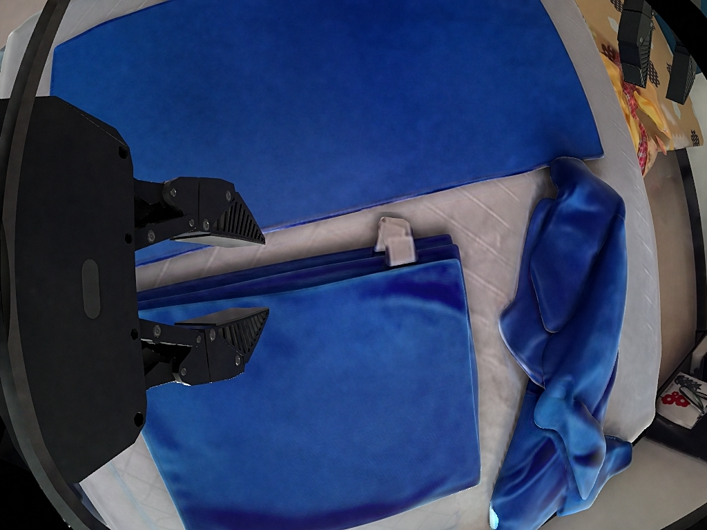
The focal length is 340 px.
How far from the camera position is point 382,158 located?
30.8 centimetres

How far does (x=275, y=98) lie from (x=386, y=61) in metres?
0.124

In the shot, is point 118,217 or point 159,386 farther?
point 159,386

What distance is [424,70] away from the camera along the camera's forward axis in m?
0.318

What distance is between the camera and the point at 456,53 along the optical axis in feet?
1.077

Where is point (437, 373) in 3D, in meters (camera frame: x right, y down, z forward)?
(0.081, 0.104, 0.306)

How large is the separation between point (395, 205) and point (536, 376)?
0.807 feet

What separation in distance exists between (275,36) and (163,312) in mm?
286

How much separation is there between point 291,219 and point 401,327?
13.8cm

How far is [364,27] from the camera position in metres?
0.302

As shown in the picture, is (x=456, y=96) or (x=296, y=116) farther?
(x=456, y=96)

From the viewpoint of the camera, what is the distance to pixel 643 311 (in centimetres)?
41.4

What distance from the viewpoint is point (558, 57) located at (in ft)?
1.209

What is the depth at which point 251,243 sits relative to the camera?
195 mm

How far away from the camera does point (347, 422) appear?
291 mm

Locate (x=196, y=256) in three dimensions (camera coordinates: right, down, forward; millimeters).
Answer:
(-141, -8, 279)
